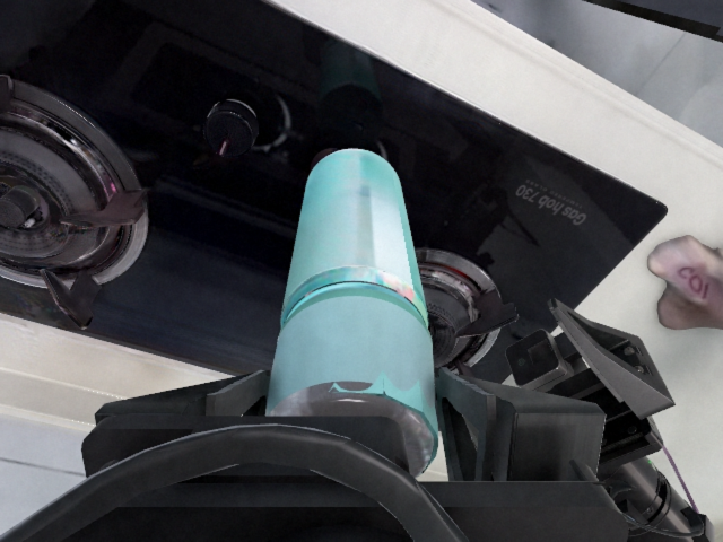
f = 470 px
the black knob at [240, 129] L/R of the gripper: left
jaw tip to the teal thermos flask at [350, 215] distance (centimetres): 8.8
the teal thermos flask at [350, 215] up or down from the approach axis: up
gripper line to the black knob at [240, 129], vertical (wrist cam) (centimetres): up by 10.2
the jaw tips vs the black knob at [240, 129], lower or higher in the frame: lower
